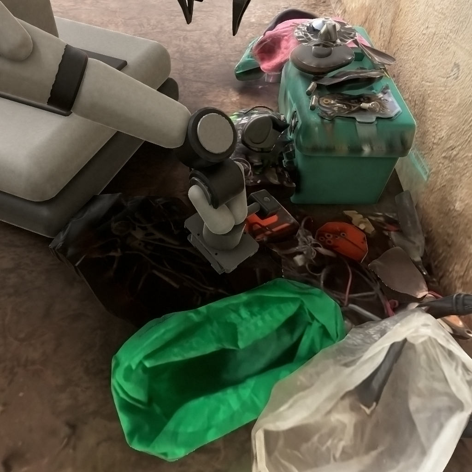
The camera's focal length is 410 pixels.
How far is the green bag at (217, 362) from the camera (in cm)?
55.9
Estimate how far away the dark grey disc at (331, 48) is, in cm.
85.8
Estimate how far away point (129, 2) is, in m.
1.464
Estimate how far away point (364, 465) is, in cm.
46.1
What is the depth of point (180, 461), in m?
0.541
